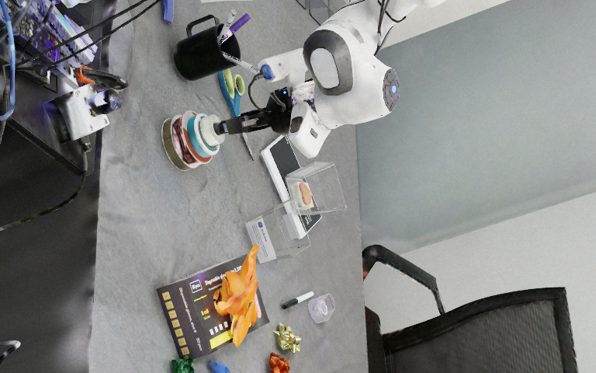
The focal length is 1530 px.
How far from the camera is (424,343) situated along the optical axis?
3.915 m

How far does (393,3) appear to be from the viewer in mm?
2547

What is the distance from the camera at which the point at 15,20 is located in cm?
228.7

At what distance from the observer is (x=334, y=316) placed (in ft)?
10.191

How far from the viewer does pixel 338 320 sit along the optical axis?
10.218ft

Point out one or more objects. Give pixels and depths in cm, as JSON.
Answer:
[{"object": "orange glove", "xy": [243, 290], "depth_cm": 258.6}, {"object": "purple tape dispenser", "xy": [325, 311], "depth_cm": 303.5}, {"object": "olive ribbon spool", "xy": [168, 150], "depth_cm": 269.9}, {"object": "gold bow", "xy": [289, 338], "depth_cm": 285.5}, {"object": "black mug", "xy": [205, 57], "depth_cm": 278.9}]

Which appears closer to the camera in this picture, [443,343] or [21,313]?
[21,313]

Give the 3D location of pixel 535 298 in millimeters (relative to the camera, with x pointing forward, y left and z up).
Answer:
(3842, -595, -282)

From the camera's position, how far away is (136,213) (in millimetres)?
2557

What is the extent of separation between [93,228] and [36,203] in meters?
0.165

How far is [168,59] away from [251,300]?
493mm

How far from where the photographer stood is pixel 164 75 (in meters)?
2.785

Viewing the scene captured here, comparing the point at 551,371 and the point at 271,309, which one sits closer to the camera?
the point at 271,309

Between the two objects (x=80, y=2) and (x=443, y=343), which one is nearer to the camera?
(x=80, y=2)

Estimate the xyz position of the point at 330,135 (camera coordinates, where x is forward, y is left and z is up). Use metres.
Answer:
(3.362, -0.071, 0.112)

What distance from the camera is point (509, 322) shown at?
3.842m

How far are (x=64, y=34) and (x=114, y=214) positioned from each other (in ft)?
0.990

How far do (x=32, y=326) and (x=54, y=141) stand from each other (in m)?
0.295
